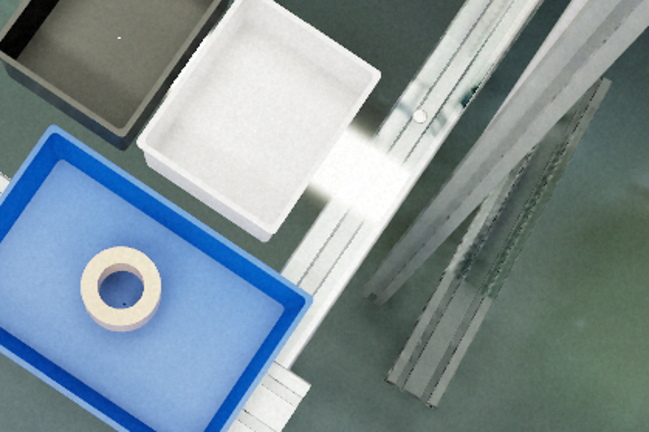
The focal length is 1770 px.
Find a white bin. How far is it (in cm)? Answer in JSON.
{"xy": [254, 39], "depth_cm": 128.3}
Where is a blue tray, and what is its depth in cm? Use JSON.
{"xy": [206, 346], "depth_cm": 124.1}
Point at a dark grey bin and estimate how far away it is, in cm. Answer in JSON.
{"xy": [101, 85], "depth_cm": 126.8}
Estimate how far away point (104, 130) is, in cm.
122.0
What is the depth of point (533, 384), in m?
2.022
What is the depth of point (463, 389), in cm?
201.4
